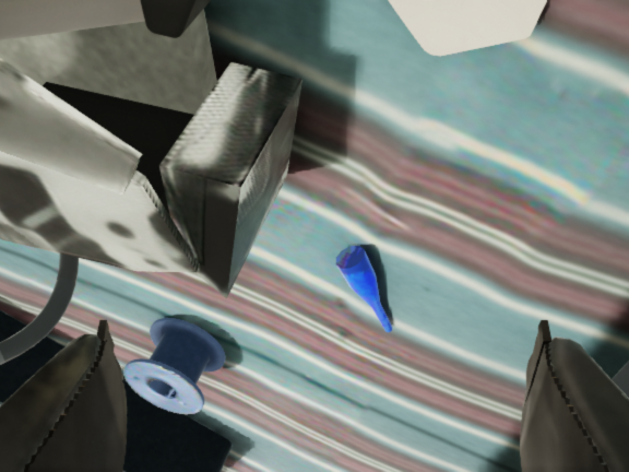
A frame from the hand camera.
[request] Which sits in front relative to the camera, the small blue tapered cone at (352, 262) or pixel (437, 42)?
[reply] pixel (437, 42)
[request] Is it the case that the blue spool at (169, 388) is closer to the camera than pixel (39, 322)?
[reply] Nope.
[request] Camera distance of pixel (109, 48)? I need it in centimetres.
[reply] 17.6
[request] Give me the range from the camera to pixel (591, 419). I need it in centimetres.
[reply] 7.1
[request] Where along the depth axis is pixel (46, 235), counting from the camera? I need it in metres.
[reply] 0.166
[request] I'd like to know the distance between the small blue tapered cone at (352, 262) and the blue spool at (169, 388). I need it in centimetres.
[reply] 10.4
